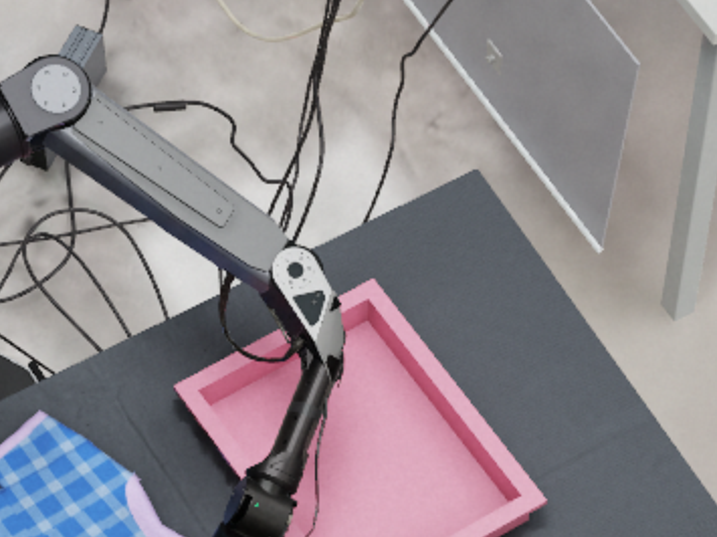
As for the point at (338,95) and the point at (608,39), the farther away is the point at (338,95).
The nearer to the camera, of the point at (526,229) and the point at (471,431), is the point at (471,431).
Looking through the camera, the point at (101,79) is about 594 centimeters away.
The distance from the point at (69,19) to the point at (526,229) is 85 centimeters.
